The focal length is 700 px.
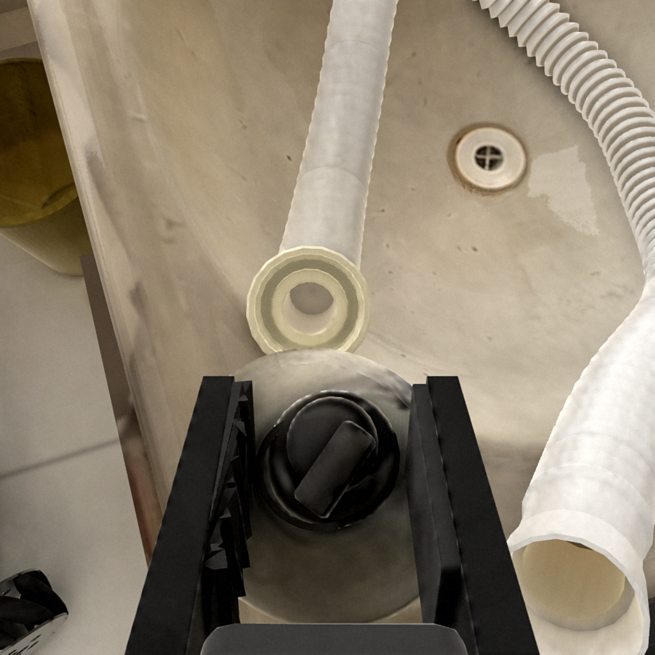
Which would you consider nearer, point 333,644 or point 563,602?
point 333,644

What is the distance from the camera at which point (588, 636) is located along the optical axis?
0.640ft

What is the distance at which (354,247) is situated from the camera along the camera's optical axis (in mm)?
338

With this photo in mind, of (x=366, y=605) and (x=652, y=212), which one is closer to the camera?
(x=366, y=605)

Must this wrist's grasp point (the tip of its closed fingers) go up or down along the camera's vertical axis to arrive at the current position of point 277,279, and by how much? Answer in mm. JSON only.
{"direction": "up", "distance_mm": 42}

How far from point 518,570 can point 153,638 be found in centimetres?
13.9

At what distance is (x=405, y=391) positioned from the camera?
17.2 cm

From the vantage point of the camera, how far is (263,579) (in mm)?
158

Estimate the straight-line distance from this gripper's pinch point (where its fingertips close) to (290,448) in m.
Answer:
0.03

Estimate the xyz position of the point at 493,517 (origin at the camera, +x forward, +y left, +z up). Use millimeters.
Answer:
(114, -27, -31)

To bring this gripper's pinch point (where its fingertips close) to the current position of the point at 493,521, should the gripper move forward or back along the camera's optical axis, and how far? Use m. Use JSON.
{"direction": "back", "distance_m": 0.039}

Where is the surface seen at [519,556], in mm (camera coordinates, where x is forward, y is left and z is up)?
(206, -56, -67)

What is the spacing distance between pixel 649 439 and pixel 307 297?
149 mm

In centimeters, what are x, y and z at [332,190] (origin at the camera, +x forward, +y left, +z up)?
(36.1, -0.3, 7.0)

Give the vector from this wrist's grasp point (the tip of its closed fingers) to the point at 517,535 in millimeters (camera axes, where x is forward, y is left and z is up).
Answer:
(31, -49, -32)

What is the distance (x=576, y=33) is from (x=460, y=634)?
0.52 m

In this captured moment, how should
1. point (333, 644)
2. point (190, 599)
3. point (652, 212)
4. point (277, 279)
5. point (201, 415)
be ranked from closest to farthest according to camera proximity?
point (333, 644), point (190, 599), point (201, 415), point (277, 279), point (652, 212)

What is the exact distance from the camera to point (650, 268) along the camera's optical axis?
39.0cm

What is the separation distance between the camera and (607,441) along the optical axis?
238mm

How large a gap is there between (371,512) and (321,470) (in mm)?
34

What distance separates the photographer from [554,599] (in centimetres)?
20.9

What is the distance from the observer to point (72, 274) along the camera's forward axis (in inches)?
46.03

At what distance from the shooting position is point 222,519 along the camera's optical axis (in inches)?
4.52

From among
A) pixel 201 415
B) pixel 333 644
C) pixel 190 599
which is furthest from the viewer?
pixel 201 415

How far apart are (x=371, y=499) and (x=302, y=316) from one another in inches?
6.57

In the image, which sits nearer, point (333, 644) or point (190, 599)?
point (333, 644)

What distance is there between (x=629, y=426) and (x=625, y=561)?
9.0 cm
